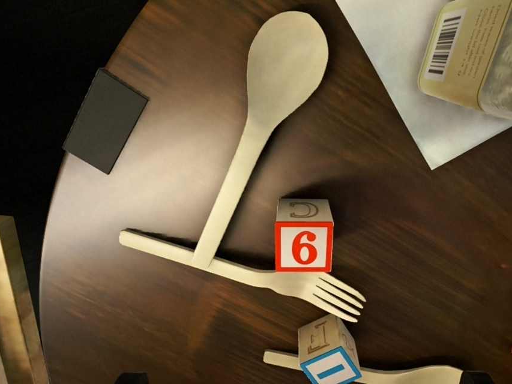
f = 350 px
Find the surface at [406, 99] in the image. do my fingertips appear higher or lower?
The fingertips are lower in the image.
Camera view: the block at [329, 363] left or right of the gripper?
The answer is right.
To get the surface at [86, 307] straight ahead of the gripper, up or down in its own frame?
To aim directly at the surface at [86, 307], the end effector must shift, in its own frame, down.
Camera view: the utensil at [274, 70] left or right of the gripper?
The answer is left.
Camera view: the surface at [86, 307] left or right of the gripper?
The answer is left.
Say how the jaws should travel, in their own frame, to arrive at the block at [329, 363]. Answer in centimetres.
You'd move 1.6 centimetres right, 8.1 centimetres down and 7.1 centimetres forward.
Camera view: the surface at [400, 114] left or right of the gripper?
The answer is right.
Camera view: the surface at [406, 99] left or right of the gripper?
The answer is right.
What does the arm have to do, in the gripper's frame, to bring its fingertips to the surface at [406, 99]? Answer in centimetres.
Using the gripper's own axes, the move from the fingertips to the surface at [406, 99] is 5.3 centimetres right, 6.8 centimetres up and 10.0 centimetres forward.
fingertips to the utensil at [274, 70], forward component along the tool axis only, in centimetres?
Approximately 10.1 centimetres.
